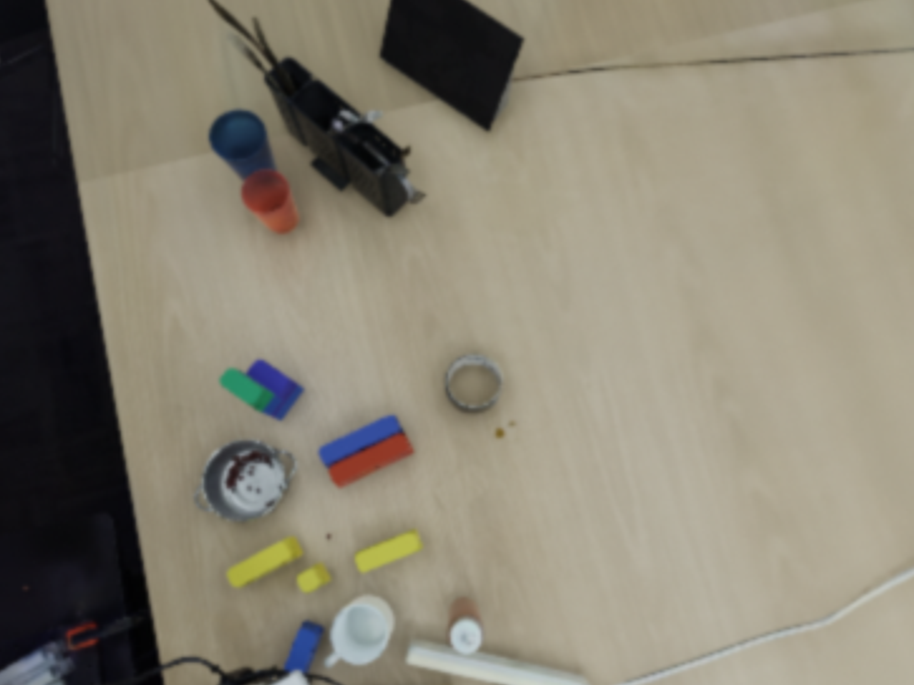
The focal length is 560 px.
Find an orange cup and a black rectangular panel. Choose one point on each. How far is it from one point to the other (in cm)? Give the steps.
Orange cup: at (278, 200), depth ≈ 93.5 cm
Black rectangular panel: at (421, 26), depth ≈ 91.4 cm
Difference across the image ≈ 36.6 cm
Depth difference = 93.5 - 91.4 = 2.1 cm
Distance = √(difference across the image² + depth difference²) = √(36.6² + 2.1²) = 36.7 cm
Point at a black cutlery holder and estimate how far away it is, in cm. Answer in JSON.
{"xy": [323, 114], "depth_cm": 92.6}
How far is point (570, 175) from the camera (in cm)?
96.0
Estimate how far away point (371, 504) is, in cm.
87.1
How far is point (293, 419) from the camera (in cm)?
89.1
